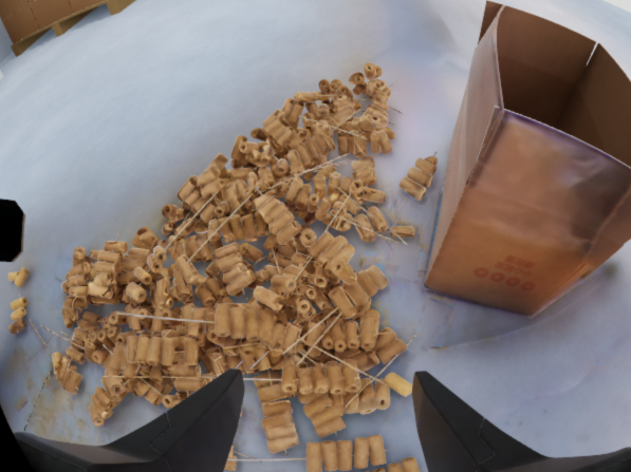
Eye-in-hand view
**What's the approach distance from the fingertips to the spot at (x=188, y=265)? (Unit: cm)**
34.3

**how far is the open brown cardboard box seen at (x=540, y=134) away from the gripper tips
(Unit: cm)**
24.6

**Say whether the spot at (x=121, y=385) is left of the gripper.**
yes

**gripper to the spot at (x=564, y=223): go left or go right?**
right

**Give me the side offset to the spot at (x=188, y=265), measured from the fingertips. (Unit: cm)**
left: 22.0

